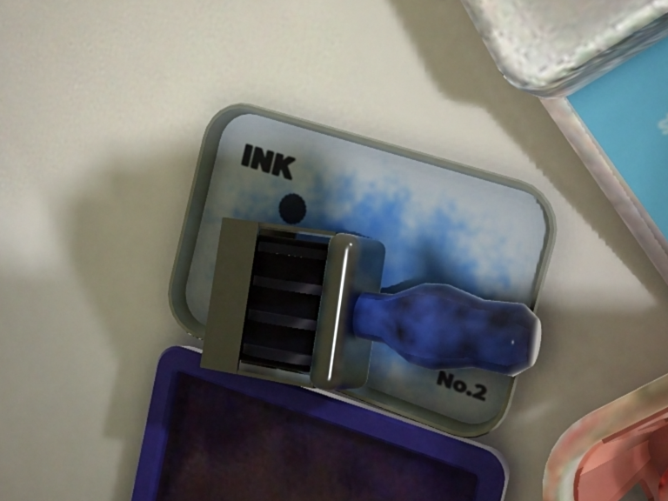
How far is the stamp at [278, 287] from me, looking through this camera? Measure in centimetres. 31.8 cm
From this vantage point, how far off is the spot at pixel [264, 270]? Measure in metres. 0.327 m
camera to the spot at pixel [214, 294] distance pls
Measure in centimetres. 32.9 cm
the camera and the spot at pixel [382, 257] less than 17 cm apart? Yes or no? no
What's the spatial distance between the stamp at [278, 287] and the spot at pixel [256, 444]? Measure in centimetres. 5.8 cm
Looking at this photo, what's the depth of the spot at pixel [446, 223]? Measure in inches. 12.9 in
